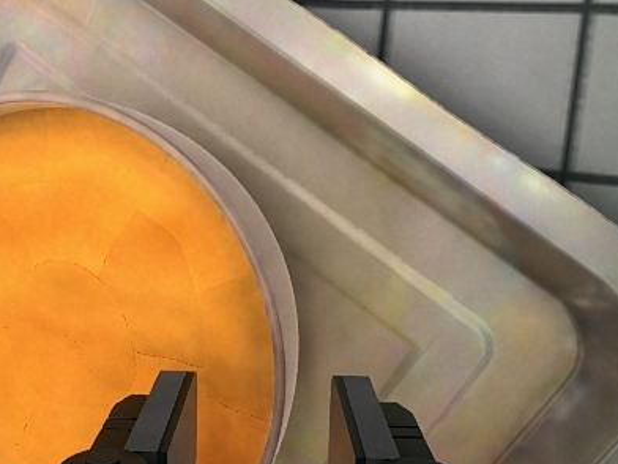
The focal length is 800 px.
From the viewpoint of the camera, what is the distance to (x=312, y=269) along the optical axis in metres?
0.217

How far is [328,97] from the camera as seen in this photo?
0.640ft

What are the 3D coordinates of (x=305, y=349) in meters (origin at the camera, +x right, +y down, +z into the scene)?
(-0.001, 0.032, 0.222)

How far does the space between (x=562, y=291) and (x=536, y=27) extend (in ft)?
0.210

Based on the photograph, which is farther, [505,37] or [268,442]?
[505,37]

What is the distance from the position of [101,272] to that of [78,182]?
0.86 inches

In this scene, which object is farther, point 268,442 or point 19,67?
point 19,67

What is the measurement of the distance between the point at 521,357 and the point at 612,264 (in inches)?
1.44

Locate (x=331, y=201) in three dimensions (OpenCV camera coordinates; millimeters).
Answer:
(6, -8, 213)

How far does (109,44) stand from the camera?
0.728 ft

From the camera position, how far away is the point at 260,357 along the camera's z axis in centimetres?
17.4

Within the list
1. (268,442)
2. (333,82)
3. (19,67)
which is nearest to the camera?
(268,442)

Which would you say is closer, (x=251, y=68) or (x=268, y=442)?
(x=268, y=442)

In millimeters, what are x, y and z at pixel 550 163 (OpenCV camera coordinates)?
(59, -17, 200)

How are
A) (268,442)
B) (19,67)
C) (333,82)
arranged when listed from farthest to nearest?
1. (19,67)
2. (333,82)
3. (268,442)

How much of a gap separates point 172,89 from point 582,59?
0.348ft

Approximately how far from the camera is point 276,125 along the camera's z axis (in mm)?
213

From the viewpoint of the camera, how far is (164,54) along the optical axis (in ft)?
0.715

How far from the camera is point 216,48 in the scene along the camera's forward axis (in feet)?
0.697

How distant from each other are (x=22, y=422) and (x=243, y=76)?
107 mm

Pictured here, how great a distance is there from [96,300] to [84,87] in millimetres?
73

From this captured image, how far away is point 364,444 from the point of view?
123 millimetres

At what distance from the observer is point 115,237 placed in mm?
179
